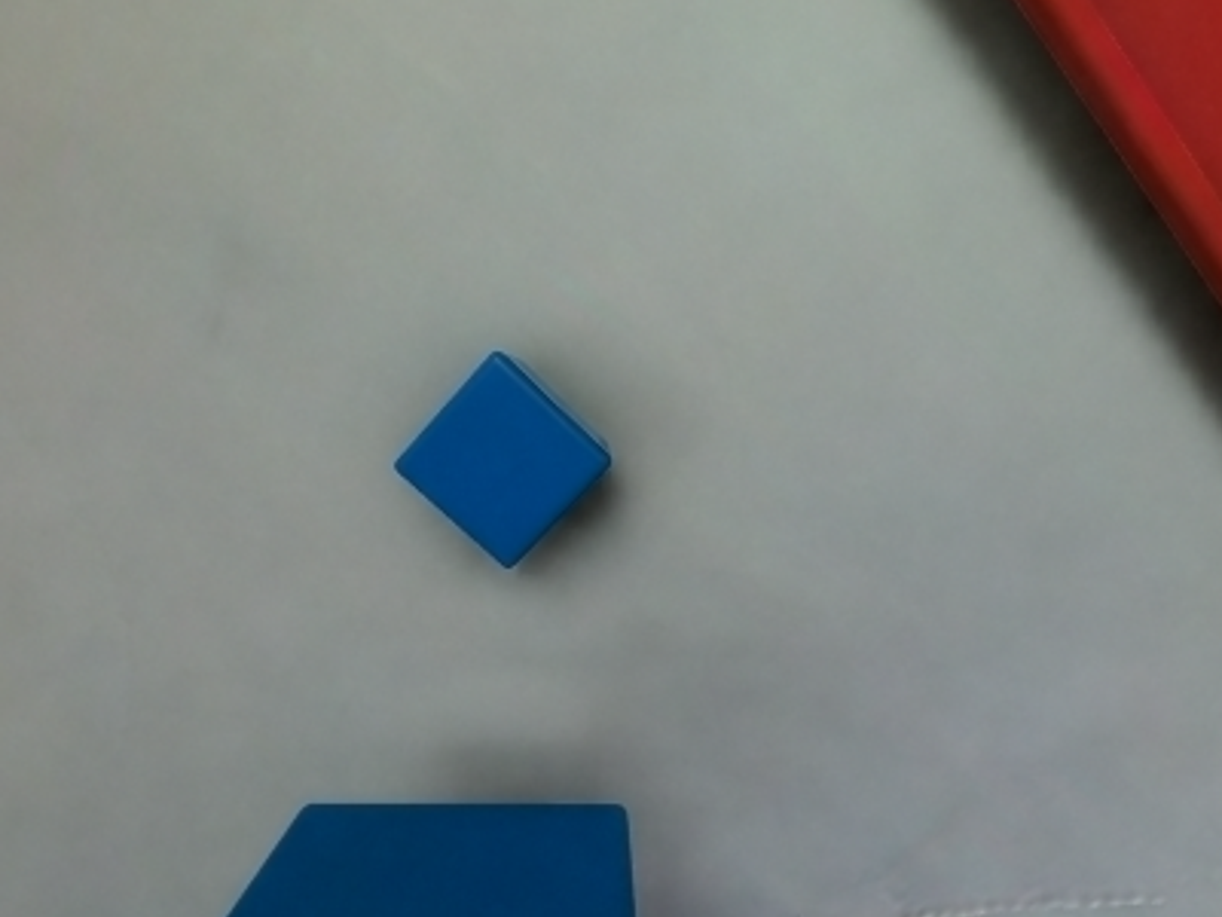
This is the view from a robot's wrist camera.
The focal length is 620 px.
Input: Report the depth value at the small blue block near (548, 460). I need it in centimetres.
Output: Its depth is about 11.3 cm.
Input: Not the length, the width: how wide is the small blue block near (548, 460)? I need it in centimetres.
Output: Just about 2.8 cm.
